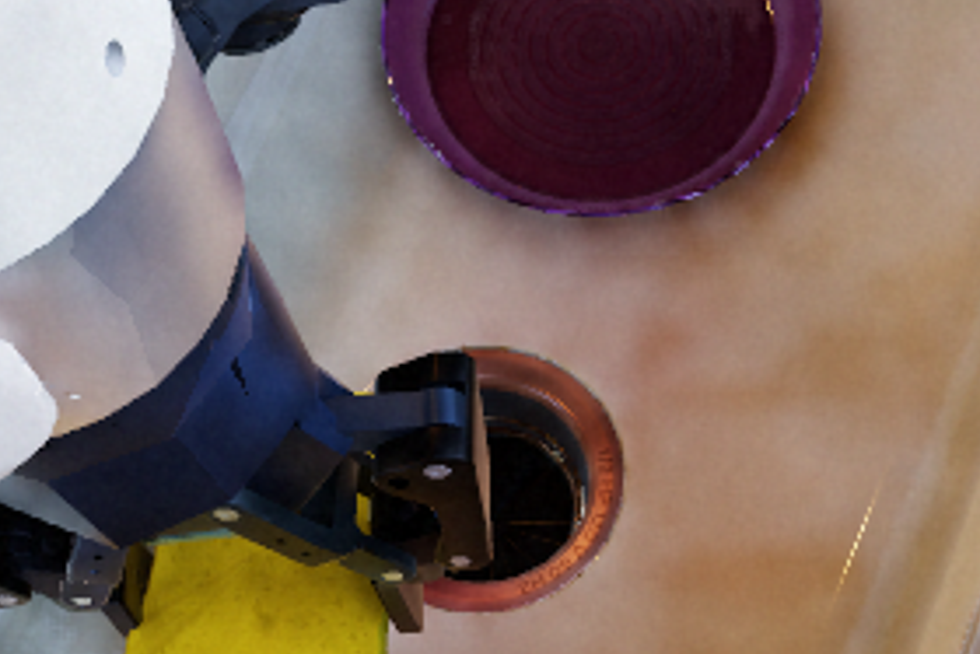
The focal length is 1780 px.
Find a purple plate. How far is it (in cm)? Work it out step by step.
Location: (488, 68)
Edge pixels: (382, 48), (818, 48)
Apparent span = 818 - 382 = 436 px
True span ≈ 18.5 cm
Distance from the camera = focal length · true span / apparent span = 1780 · 18.5 / 436 = 75.5 cm
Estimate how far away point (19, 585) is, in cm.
44.6
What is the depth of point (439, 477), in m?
0.392
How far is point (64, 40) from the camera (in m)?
0.260
